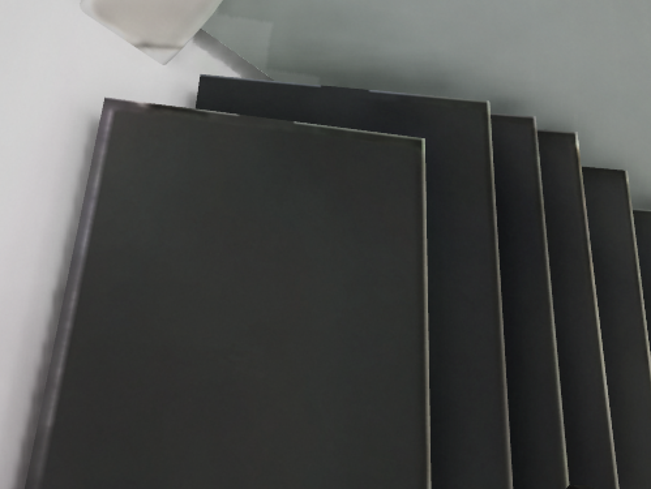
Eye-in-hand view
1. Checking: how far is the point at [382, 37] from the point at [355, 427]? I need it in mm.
Approx. 140 millimetres
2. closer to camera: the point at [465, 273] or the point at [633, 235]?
The point at [465, 273]
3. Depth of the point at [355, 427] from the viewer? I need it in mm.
Approx. 218 millimetres
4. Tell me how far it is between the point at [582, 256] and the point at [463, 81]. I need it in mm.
Approx. 71 millimetres
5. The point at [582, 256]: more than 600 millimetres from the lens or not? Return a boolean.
False
